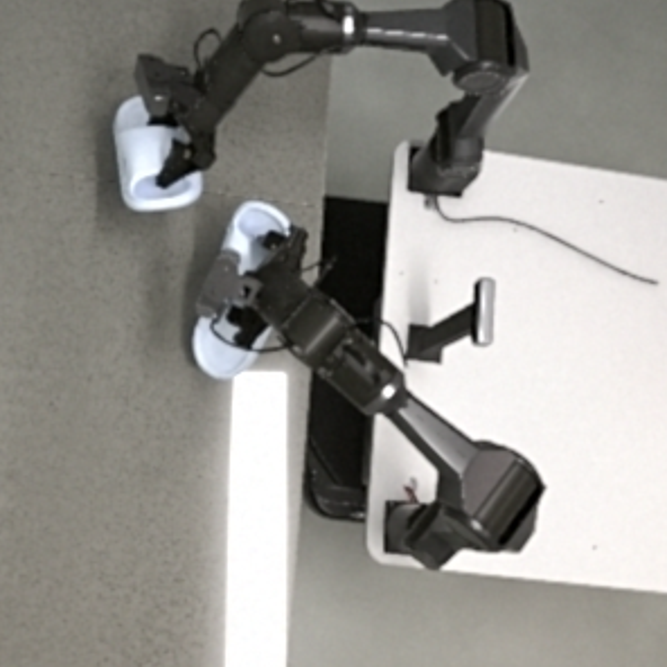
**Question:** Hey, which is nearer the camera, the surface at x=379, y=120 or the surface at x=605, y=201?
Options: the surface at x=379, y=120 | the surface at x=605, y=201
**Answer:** the surface at x=605, y=201

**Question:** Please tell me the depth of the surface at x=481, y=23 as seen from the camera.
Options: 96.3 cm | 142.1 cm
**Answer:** 96.3 cm

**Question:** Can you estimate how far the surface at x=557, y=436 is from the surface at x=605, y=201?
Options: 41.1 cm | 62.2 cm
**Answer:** 41.1 cm

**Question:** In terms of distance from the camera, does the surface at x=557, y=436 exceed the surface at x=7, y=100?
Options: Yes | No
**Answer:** Yes

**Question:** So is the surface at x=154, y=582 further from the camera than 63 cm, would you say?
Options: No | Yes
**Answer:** Yes

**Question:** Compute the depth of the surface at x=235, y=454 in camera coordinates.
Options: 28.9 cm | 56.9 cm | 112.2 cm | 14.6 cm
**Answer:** 112.2 cm

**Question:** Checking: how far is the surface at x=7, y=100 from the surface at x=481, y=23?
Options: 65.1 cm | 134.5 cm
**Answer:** 65.1 cm

